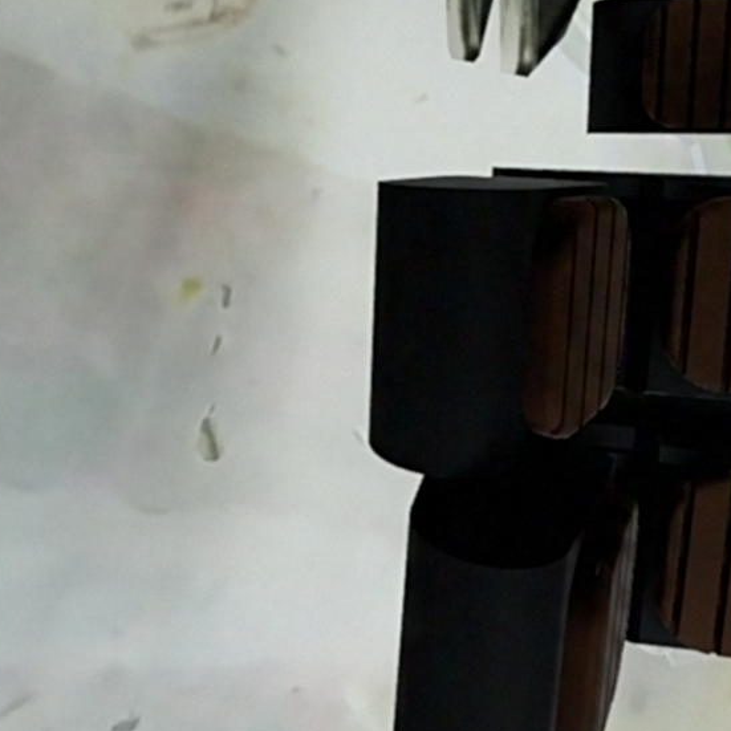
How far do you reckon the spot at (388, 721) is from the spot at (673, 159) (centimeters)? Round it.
~22 cm
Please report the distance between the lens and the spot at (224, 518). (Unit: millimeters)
~205 mm
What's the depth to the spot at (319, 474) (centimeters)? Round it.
~22 cm
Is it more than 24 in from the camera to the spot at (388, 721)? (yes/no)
no
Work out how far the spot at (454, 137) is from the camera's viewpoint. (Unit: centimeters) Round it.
~21 cm
